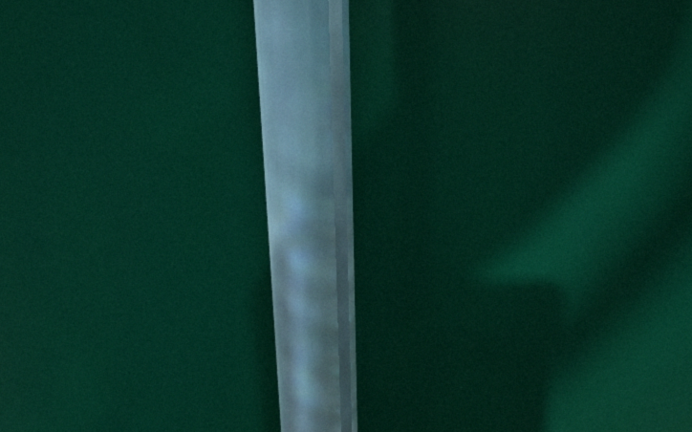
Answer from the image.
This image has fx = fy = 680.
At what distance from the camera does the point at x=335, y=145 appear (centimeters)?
Around 5.4 cm.

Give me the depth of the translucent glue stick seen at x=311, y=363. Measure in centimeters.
Its depth is about 6.0 cm.

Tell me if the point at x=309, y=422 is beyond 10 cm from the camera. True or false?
false

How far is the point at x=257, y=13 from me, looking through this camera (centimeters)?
Maybe 5.1 cm.

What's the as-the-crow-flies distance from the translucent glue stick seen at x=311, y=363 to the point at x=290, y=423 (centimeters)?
The distance is about 0.8 cm.

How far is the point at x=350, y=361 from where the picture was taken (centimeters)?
Close to 6.2 cm.

